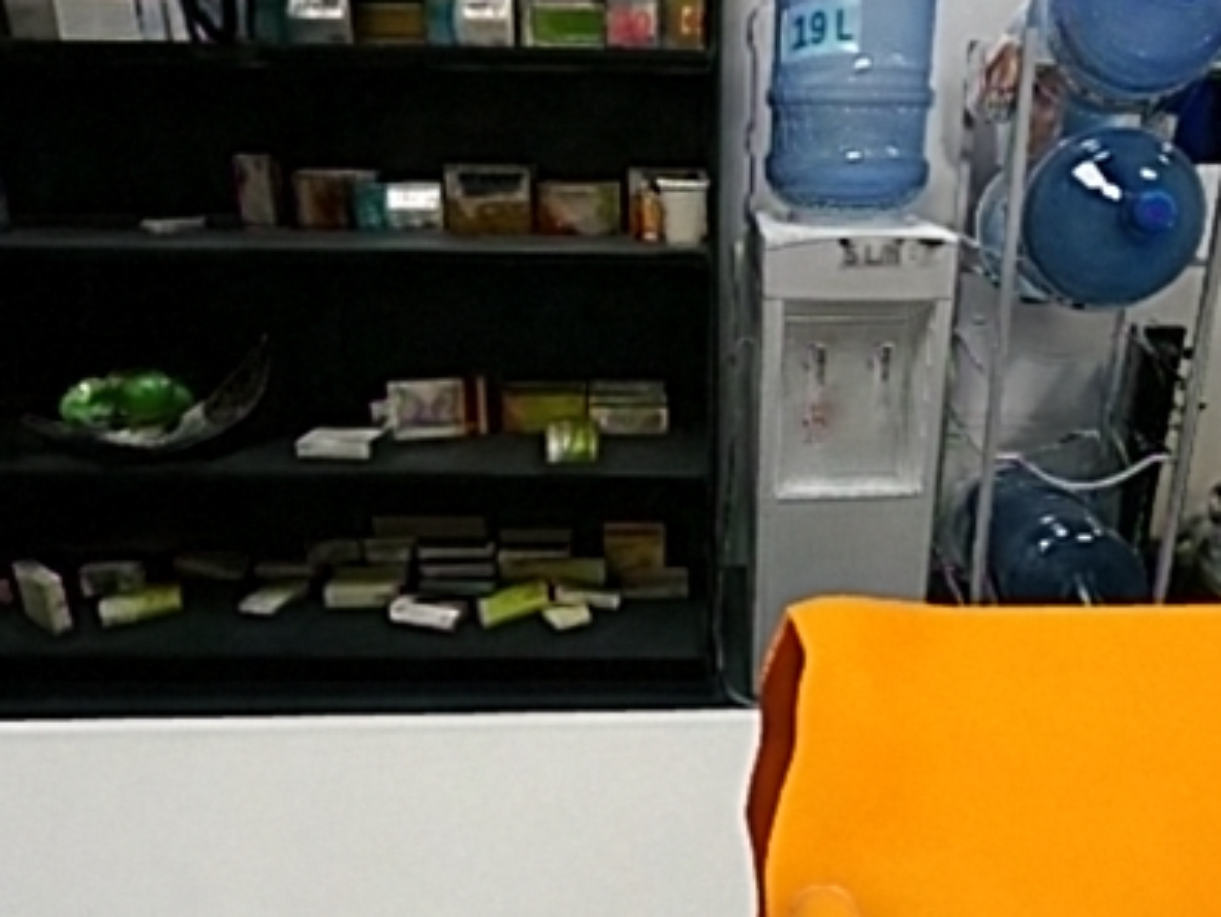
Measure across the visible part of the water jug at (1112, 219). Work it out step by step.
Physical span ≈ 27.4 cm
Edges: (1112, 127), (1112, 306)
Apparent span = 306 − 127 = 179 px
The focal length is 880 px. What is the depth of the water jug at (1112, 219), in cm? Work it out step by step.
Distance from the camera = focal length × physical span / apparent span = 880 × 27.4 / 179 = 134.7 cm
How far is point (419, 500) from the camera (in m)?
1.920
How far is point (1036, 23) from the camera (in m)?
1.377
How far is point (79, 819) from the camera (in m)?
0.342
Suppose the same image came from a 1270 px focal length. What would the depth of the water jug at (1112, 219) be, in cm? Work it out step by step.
Distance from the camera = focal length × physical span / apparent span = 1270 × 27.4 / 179 = 194.4 cm
